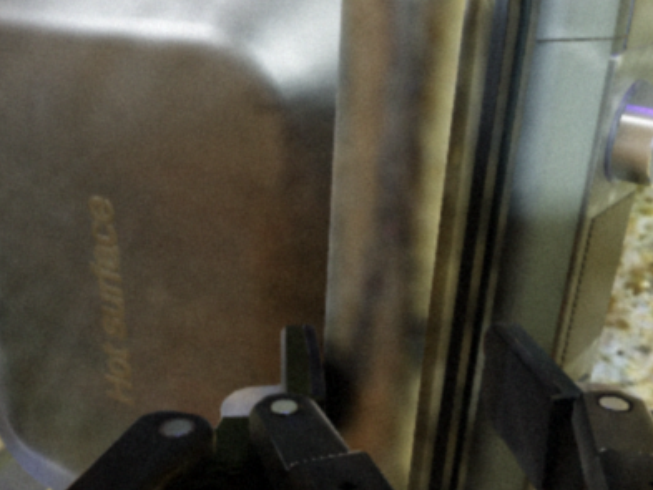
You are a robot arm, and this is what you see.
foreground pick, the surface at (296,0) vs the surface at (339,457): The surface at (339,457)
foreground pick, the surface at (123,308) vs the surface at (505,85): The surface at (505,85)
foreground pick, the surface at (132,346) vs the surface at (270,288): The surface at (270,288)
the surface at (128,158) depth (from camera): 21.9 centimetres
estimated 3D distance, the surface at (270,288) to the surface at (132,346): 6.6 centimetres
point-to-point distance the surface at (123,308)–the surface at (339,457): 16.2 centimetres
